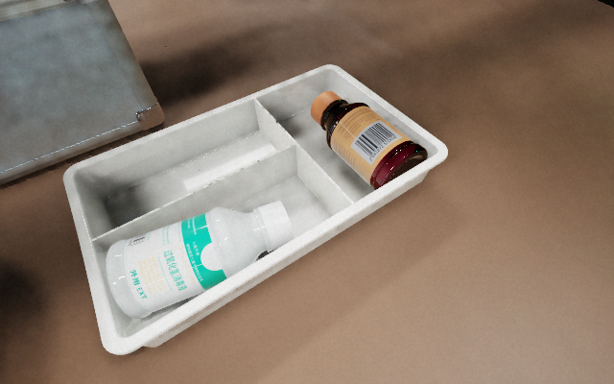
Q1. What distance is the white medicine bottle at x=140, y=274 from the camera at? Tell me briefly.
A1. Depth: 15.7 centimetres.

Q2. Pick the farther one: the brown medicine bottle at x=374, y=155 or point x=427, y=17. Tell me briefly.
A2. Point x=427, y=17 is more distant.

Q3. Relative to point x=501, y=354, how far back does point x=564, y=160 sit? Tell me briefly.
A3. Something like 8.6 centimetres.

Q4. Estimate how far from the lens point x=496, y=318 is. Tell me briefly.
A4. Estimated at 18.3 centimetres.

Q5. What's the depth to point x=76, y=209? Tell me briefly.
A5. 19.2 centimetres from the camera.

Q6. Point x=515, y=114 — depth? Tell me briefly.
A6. 29.4 centimetres or so.

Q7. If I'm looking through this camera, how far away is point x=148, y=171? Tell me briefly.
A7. Maybe 24.5 centimetres.

